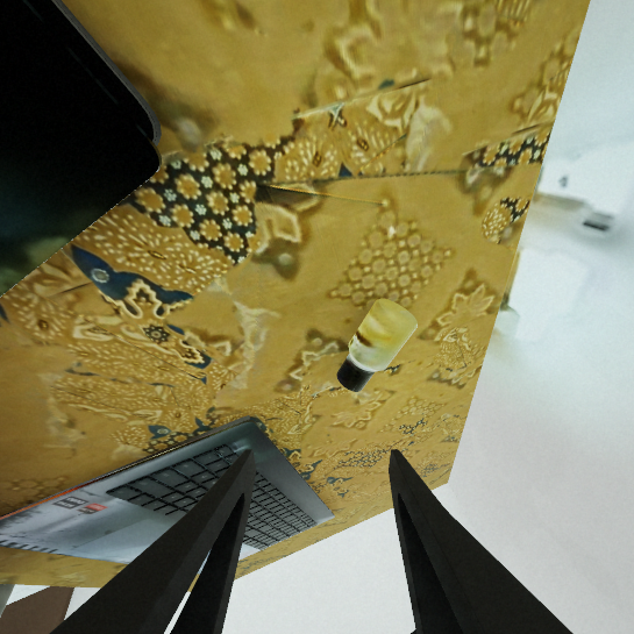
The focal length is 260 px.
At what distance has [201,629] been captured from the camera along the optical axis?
0.076 metres

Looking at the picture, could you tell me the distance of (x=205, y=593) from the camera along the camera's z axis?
0.267ft

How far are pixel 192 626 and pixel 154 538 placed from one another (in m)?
0.308

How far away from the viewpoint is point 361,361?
0.173 metres

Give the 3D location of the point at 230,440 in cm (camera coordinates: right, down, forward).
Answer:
(-7.1, 10.7, 22.4)

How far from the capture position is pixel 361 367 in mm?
178

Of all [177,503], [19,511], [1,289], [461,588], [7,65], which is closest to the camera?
[461,588]

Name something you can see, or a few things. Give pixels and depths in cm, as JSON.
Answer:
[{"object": "small bottle", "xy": [376, 356], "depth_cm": 16.8}]

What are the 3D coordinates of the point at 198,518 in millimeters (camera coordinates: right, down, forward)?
(-32, 56, 73)

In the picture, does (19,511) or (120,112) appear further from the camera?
(19,511)

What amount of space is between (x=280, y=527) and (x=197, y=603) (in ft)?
1.282

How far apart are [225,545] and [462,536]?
77mm

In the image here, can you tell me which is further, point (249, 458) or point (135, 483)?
point (135, 483)

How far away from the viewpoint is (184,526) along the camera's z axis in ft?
0.232

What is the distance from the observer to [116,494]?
225 millimetres

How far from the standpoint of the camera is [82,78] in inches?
3.08

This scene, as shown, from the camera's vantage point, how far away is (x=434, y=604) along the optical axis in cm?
7.5

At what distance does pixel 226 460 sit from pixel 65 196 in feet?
0.747
